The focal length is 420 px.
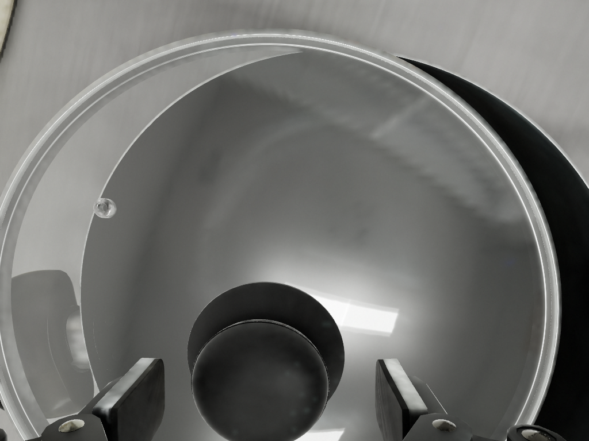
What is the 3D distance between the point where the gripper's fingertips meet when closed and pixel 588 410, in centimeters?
14.2

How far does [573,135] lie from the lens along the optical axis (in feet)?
0.806

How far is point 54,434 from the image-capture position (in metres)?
0.095

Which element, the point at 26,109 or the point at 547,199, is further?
the point at 26,109

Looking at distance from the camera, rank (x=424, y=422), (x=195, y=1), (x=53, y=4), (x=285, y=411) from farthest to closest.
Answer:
(x=53, y=4), (x=195, y=1), (x=285, y=411), (x=424, y=422)

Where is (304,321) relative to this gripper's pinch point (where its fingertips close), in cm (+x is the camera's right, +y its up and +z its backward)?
(1.2, 1.9, -0.1)

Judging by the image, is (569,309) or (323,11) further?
(323,11)

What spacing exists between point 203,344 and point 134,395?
0.131 ft

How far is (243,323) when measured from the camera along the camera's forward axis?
13.8cm

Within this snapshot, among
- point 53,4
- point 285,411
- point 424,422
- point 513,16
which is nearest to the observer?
point 424,422

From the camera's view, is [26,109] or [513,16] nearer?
[513,16]

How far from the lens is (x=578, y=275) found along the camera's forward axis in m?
0.200

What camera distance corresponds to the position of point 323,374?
0.138m

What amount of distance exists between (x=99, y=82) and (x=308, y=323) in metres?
0.121

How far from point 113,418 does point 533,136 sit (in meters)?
0.173

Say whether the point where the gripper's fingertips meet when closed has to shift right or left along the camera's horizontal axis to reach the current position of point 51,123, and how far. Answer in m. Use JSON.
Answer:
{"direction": "left", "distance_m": 0.087}

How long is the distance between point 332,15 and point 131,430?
25.0 centimetres

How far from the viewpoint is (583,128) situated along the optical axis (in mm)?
244

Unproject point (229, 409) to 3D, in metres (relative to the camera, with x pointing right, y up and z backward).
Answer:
(-0.021, -0.060, -0.135)

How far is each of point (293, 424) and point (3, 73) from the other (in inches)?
13.59

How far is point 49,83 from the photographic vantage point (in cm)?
31.9

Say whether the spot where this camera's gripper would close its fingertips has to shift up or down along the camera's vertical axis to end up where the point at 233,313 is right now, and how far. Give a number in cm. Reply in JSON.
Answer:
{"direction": "up", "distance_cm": 2.2}

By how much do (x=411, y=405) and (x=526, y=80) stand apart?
0.713ft

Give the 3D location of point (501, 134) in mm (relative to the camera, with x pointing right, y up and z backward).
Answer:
(98, 41, -200)

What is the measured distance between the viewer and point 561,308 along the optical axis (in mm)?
176

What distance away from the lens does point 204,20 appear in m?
0.285

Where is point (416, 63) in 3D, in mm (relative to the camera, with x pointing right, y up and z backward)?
(47, 61, -164)
